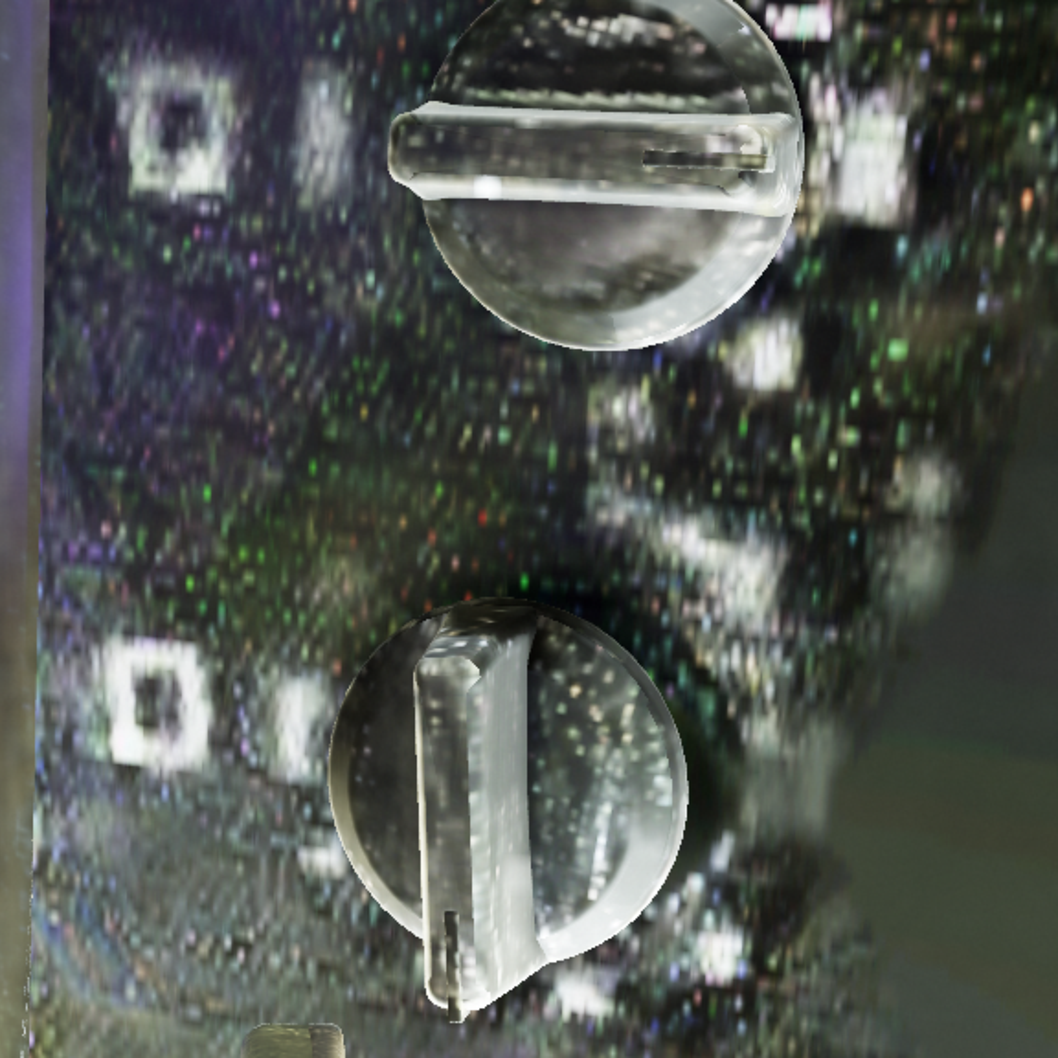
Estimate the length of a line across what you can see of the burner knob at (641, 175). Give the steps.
Actual size ≈ 4.5 cm
Edges: (391, 175), (802, 175)
Size in pixels = 802 − 391 = 411 px
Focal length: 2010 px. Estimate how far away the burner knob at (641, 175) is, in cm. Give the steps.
Distance from the camera = focal length × actual size ÷ size in pixels = 2010 × 4.5 ÷ 411 = 22.0 cm
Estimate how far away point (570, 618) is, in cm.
23.3
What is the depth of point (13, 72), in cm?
25.1
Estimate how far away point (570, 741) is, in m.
0.229
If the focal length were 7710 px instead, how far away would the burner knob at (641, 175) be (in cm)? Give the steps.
Distance from the camera = focal length × actual size ÷ size in pixels = 7710 × 4.5 ÷ 411 = 84.4 cm
